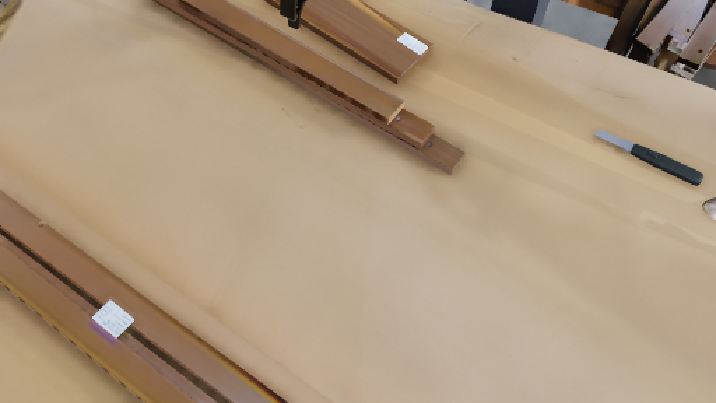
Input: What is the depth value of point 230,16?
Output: 148 cm.
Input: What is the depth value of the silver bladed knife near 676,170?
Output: 138 cm.
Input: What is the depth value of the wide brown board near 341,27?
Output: 153 cm.
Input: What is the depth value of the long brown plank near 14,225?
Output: 143 cm.
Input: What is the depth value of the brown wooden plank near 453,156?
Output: 137 cm.
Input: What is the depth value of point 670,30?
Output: 182 cm.
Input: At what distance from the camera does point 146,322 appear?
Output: 135 cm.
